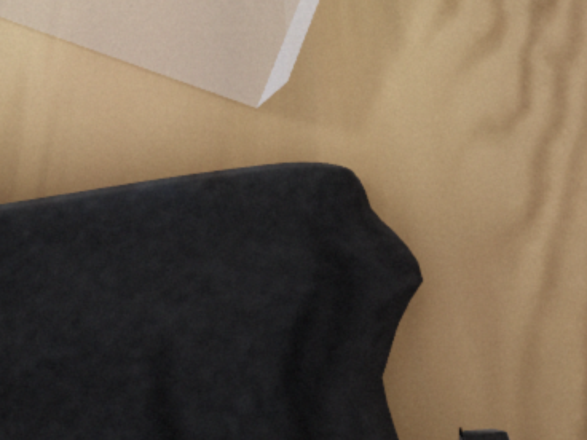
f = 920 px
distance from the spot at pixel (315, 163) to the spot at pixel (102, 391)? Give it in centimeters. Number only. 8.8
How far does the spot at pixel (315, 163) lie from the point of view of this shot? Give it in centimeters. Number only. 27.1
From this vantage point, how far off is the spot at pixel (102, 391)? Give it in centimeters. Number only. 24.2
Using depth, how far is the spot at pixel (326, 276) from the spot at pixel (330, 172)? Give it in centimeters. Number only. 3.5
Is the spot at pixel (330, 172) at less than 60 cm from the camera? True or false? True
